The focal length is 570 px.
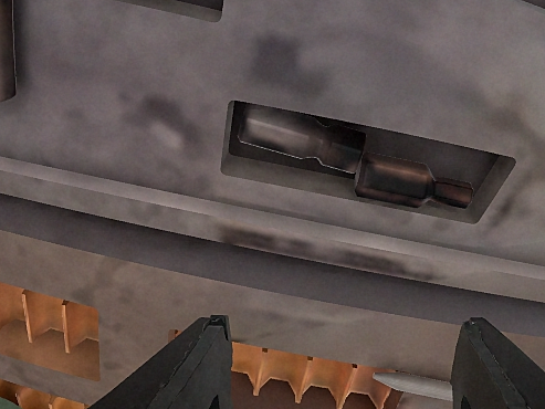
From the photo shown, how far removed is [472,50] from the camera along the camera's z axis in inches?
4.37

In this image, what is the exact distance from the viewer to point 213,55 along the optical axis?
4.69 inches

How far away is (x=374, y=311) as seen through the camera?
13.5cm

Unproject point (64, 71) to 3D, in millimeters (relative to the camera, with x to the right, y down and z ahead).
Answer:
(-49, -31, 125)

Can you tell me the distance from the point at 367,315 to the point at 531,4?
0.272 feet

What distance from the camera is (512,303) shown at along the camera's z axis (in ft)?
0.474

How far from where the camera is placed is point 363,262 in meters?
0.137

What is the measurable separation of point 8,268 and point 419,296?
0.361ft

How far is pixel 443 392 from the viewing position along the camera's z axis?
14.3cm

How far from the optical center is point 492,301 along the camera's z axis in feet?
0.473

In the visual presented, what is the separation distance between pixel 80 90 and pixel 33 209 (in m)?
0.038

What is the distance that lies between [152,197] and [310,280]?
4.4 centimetres

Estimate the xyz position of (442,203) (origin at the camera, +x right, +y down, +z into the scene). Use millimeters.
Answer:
(42, 0, 135)

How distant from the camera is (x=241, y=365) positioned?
17.5 cm

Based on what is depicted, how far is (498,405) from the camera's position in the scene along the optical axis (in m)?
0.064

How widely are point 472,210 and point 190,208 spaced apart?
7.1 cm

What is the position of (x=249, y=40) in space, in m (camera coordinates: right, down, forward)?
(-0.005, -0.035, 0.116)
